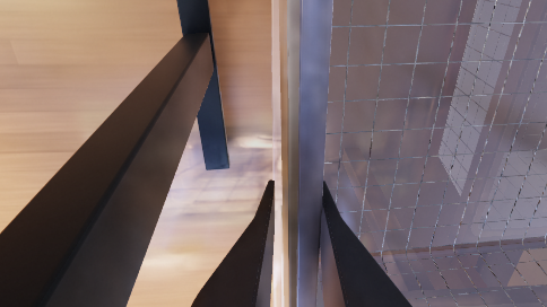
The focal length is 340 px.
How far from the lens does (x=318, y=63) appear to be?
115 millimetres

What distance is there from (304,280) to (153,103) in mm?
260

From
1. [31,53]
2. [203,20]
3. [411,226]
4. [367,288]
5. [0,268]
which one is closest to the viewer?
[367,288]

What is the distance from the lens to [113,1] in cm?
72.1

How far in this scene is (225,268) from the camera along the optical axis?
0.403 ft

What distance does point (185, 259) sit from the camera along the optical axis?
112.0 cm

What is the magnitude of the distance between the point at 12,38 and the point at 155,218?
0.716 meters

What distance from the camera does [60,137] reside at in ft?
2.888

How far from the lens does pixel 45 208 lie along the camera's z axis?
21.3cm

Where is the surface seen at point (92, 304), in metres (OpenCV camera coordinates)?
(-0.101, 0.084, 0.197)

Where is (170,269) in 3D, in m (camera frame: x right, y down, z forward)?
(-0.336, 0.378, 1.140)

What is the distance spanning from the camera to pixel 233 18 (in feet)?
2.446

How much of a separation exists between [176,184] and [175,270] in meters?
0.348

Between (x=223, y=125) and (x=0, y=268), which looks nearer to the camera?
(x=0, y=268)

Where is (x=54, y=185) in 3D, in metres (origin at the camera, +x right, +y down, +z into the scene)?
(-0.146, 0.021, 0.234)

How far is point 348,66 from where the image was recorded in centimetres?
29.9

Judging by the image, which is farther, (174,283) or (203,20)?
(174,283)

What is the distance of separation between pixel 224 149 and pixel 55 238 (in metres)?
0.639

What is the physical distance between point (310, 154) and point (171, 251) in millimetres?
1068

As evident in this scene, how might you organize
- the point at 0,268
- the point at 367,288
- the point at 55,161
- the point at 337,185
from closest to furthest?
1. the point at 367,288
2. the point at 0,268
3. the point at 337,185
4. the point at 55,161

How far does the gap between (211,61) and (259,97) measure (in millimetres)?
181

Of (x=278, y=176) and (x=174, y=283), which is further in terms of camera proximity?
(x=174, y=283)

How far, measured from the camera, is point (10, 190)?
956 millimetres
